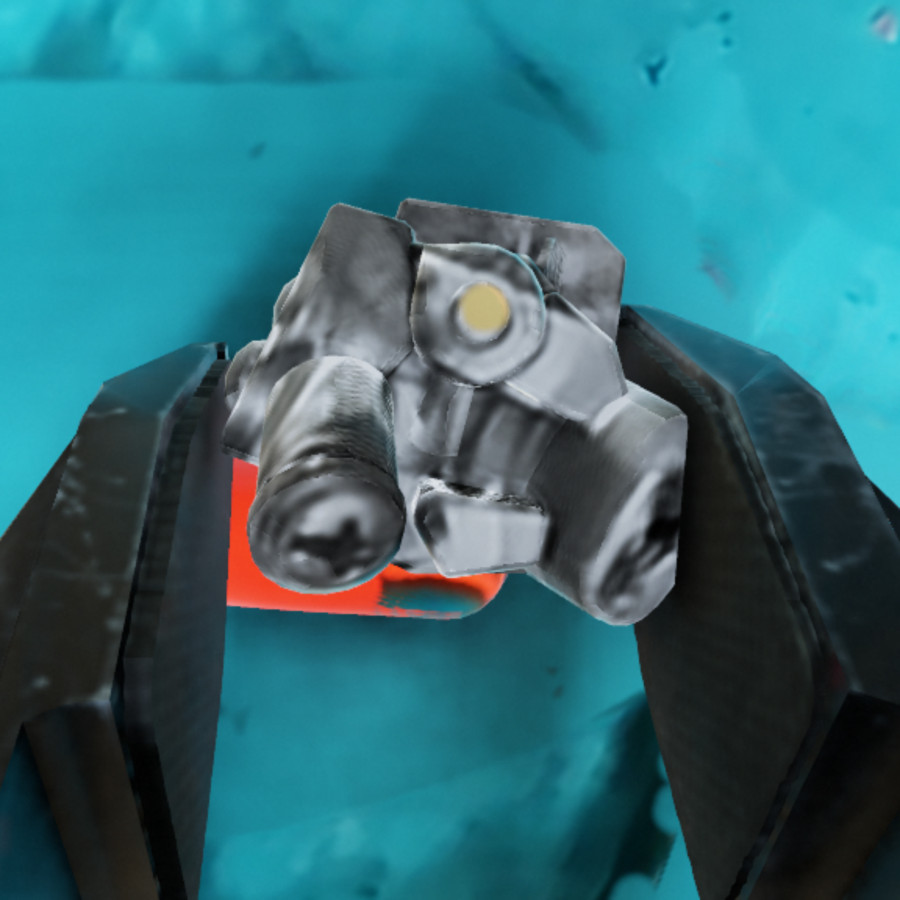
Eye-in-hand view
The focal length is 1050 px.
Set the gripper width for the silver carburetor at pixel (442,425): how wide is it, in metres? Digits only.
0.036
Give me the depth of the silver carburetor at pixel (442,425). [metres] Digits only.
0.081
